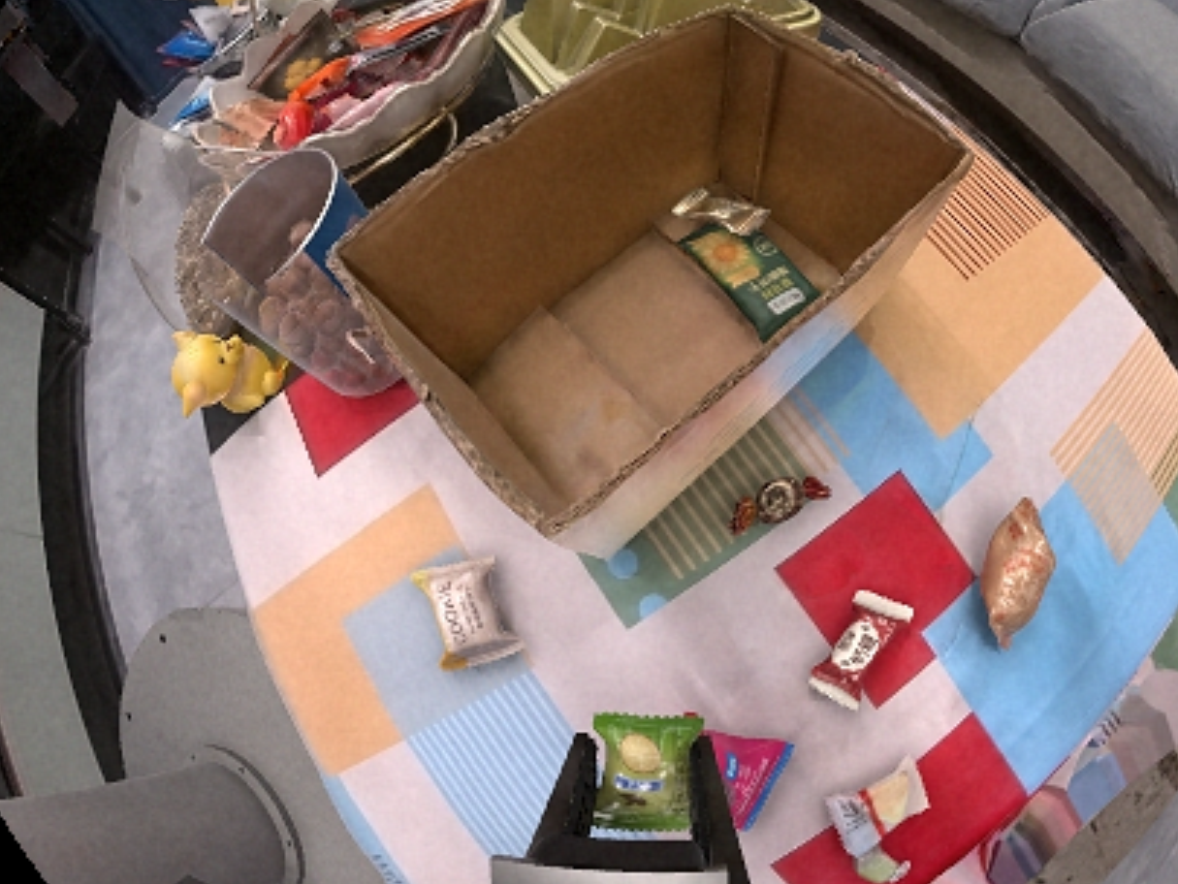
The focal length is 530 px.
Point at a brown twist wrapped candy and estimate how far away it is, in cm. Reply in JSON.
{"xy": [792, 495], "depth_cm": 28.5}
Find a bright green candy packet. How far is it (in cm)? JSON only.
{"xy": [632, 789], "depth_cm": 12.9}
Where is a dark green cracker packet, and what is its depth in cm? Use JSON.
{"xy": [760, 260], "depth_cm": 31.7}
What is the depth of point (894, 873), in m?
0.214
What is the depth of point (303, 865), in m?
0.313
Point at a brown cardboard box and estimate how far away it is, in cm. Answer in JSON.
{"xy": [658, 370], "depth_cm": 31.5}
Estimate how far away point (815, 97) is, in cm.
23.7
